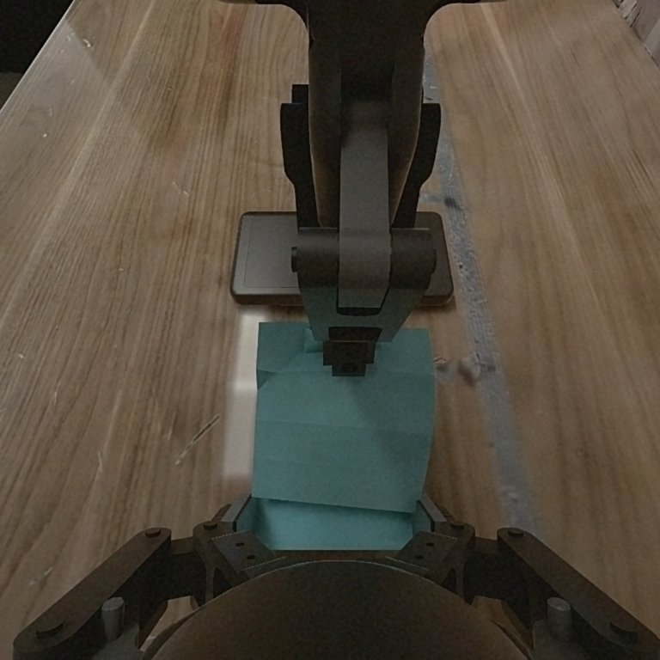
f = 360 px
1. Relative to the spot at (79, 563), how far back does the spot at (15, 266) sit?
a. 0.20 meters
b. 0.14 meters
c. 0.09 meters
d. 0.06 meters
c
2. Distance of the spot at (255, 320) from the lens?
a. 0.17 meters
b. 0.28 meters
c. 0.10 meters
b
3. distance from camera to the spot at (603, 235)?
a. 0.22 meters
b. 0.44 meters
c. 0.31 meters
c
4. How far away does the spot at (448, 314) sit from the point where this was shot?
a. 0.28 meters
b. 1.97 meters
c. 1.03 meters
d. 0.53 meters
a
